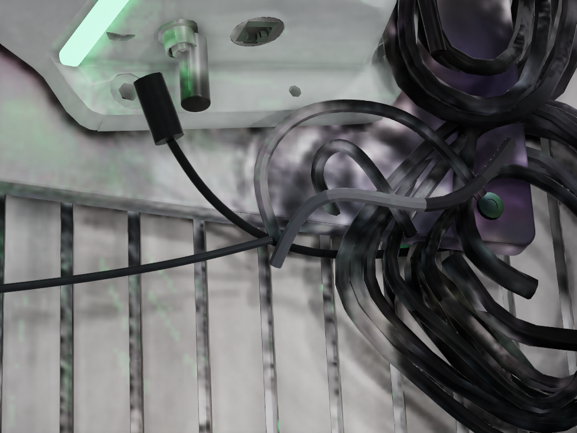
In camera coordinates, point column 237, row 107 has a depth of 895 mm.
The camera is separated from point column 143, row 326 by 868 mm.
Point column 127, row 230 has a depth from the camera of 887 mm.
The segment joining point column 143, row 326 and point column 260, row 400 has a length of 59 mm.
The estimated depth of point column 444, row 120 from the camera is 948 mm.
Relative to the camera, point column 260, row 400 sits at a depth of 871 mm.
